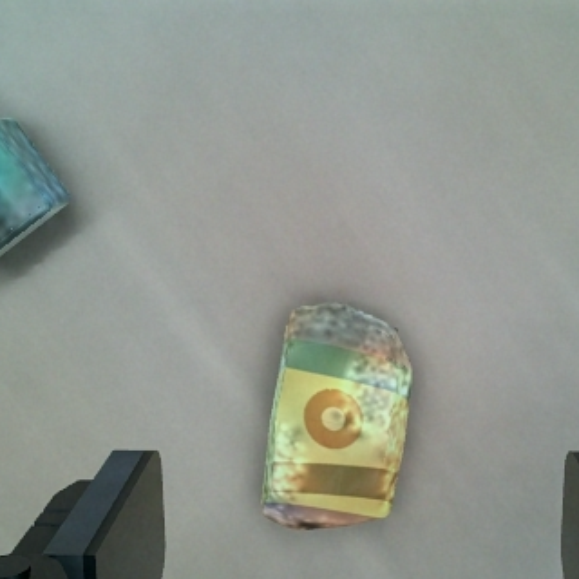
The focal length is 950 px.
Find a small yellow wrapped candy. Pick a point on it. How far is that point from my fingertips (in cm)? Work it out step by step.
Where the fingertips would meet: at (361, 507), depth: about 15.3 cm
Small yellow wrapped candy: at (333, 462), depth: about 25.7 cm
Ahead = object depth - fingertip depth = 25.7 - 15.3 = 10.4 cm
Right of the fingertips: about -0.4 cm
Down from the fingertips: about 1.2 cm
Total distance = sqrt(ahead^2 + right^2 + down^2) = sqrt(10.4^2 + (-0.4)^2 + 1.2^2) = 10.5 cm
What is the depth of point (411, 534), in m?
0.275
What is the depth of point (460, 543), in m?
0.275
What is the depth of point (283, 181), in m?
0.254
